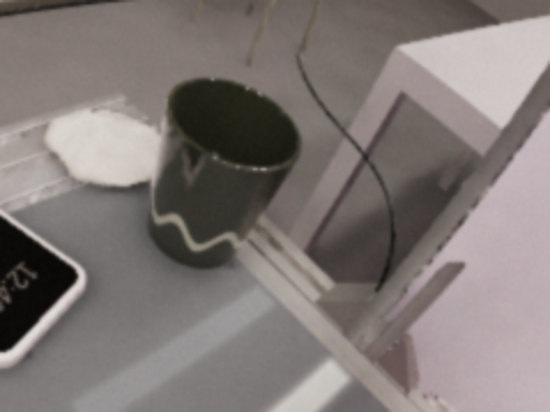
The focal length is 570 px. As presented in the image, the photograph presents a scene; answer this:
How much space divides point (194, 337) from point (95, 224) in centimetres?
10.0

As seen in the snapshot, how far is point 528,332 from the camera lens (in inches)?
11.68

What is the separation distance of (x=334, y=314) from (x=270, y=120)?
0.442 feet

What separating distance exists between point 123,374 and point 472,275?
0.198 meters

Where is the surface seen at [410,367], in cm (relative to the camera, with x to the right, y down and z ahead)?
(9.0, 10.4, 35.5)

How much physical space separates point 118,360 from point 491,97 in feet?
2.264

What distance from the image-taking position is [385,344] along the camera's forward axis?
0.355 m

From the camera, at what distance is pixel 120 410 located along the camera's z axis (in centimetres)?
27.4

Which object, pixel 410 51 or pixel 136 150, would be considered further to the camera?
pixel 410 51

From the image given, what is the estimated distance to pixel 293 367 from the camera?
337 mm

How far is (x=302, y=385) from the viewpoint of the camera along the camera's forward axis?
12.97 inches

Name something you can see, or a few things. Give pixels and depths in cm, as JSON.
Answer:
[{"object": "tumbler", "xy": [199, 196], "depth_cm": 31.0}]

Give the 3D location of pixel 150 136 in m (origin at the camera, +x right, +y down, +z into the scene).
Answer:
(-0.092, -0.052, 0.415)

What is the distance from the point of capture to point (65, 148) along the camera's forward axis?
1.249ft

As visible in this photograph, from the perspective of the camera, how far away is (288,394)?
1.054 feet

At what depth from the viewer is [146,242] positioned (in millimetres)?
362
